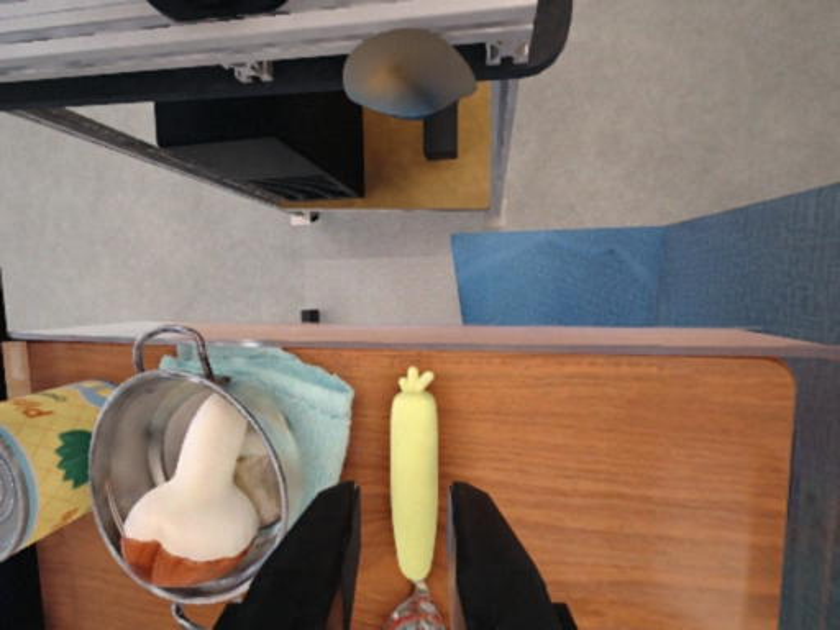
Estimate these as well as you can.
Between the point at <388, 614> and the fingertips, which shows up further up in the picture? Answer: The fingertips.
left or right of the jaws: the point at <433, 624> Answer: Right.
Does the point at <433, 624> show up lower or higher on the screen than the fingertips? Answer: Lower.
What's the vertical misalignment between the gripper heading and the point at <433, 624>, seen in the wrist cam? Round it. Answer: Down: 4 inches.
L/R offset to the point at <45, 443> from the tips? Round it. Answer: Left: 6 inches.
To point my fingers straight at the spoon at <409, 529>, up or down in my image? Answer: Down.
